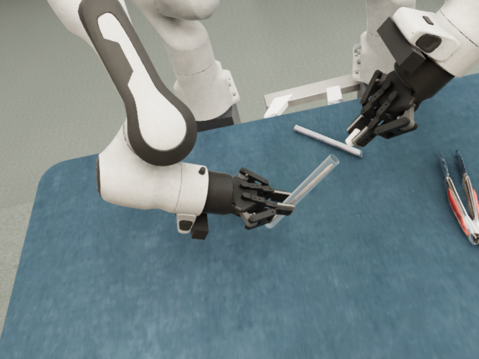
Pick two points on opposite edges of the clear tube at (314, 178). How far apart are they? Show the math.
Actual size ≈ 12.0 cm
Endpoints: (289, 203), (336, 157)
Apparent size = √((336 − 289)² + (203 − 157)²) = 66 px
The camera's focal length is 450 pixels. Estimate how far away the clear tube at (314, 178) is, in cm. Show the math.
Depth = focal length × actual size ÷ apparent size = 450 × 12.0 ÷ 66 = 81.8 cm
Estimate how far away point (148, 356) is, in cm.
82.1
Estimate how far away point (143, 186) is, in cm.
71.5
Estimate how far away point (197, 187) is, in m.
0.743
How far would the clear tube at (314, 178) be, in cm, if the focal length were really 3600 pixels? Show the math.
Depth = focal length × actual size ÷ apparent size = 3600 × 12.0 ÷ 66 = 654.5 cm
